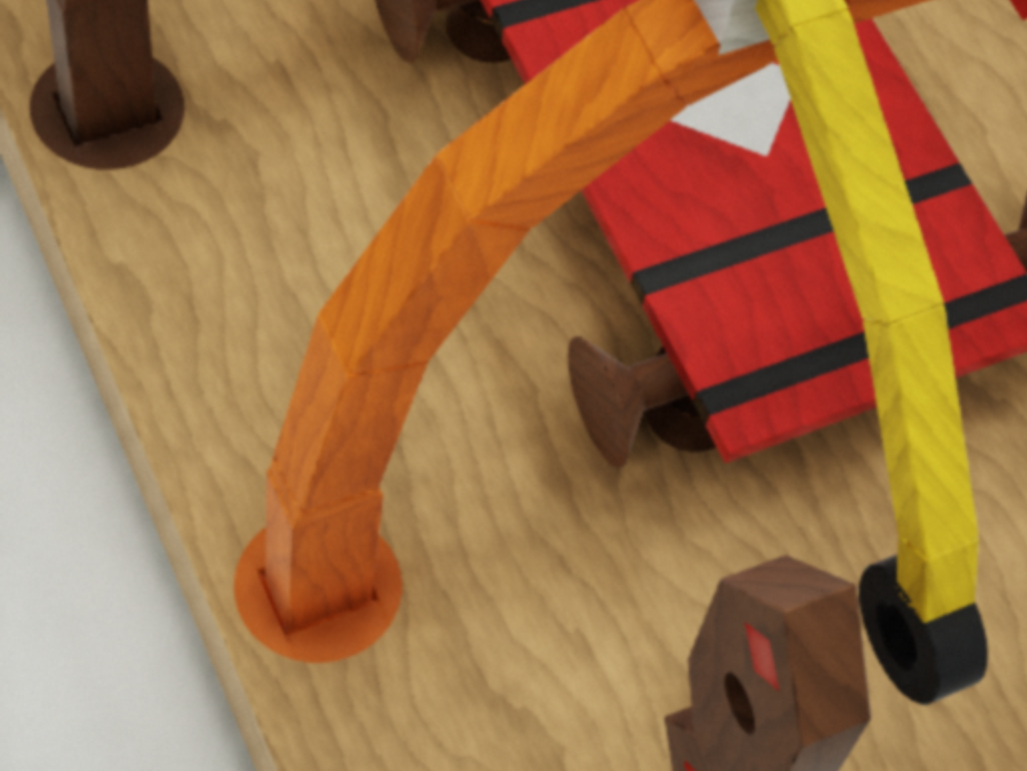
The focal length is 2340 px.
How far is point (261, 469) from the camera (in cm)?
40.2
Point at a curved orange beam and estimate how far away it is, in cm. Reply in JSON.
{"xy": [341, 395], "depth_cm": 32.6}
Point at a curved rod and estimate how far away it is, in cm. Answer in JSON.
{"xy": [927, 585], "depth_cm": 29.8}
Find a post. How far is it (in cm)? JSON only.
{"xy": [759, 721], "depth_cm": 29.8}
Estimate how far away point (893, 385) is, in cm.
28.6
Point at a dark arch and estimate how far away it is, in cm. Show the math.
Location: (113, 9)
Edge pixels: (52, 46), (150, 37)
Size in pixels = sqrt((150 - 52)^2 + (46 - 37)^2) = 98 px
Physical size: about 1.8 cm
Distance = focal length * physical size / size in pixels = 2340 * 1.8 / 98 = 43.0 cm
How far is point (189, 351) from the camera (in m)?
0.411
